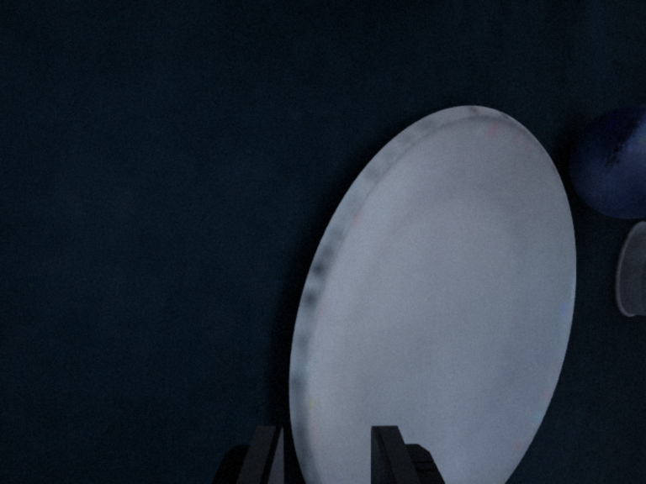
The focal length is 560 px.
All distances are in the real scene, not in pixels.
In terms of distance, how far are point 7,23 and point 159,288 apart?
0.082m

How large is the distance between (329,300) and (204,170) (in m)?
0.064

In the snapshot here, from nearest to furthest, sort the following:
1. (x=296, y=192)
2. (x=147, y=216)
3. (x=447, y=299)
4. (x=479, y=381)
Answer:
(x=147, y=216) → (x=296, y=192) → (x=447, y=299) → (x=479, y=381)

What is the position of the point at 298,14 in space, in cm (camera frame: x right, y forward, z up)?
(-0.9, 19.3, 7.8)

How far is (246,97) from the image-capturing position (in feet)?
0.606

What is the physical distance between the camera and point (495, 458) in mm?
300

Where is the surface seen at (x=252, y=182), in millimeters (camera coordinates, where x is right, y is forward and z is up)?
(-24, 191, 20)

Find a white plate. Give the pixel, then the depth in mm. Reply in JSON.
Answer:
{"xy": [443, 274], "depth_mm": 264}

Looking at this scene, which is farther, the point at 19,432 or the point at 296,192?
the point at 296,192

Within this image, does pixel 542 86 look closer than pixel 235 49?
No

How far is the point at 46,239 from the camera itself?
0.496ft

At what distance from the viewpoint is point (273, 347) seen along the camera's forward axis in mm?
207

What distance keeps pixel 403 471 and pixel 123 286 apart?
96 mm

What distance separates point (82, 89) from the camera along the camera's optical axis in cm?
15.2

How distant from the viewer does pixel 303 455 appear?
20.3cm

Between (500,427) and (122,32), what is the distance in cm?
26.6

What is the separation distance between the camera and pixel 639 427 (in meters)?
0.474

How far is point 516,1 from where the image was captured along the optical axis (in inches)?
10.80
